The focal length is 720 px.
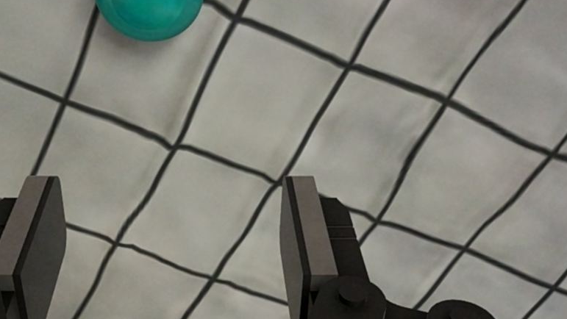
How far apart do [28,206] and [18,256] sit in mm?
16

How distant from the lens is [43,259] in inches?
5.92

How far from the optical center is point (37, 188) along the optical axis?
0.513 feet

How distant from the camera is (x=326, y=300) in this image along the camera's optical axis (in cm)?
13.1

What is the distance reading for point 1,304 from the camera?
12.4 cm

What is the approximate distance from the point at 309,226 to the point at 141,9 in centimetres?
8.4

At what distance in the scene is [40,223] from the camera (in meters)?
0.147

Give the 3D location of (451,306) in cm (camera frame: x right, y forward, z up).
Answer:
(2.9, 13.1, -2.6)

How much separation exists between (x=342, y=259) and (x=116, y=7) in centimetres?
9.7

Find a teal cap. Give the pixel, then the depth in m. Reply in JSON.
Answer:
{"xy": [144, 1], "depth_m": 0.194}

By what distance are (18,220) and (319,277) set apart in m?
0.063

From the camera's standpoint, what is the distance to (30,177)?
0.160 meters

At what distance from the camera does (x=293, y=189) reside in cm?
16.2

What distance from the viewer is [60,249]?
0.167 m

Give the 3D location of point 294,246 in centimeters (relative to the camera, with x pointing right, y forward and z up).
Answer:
(0.2, 15.0, -1.8)
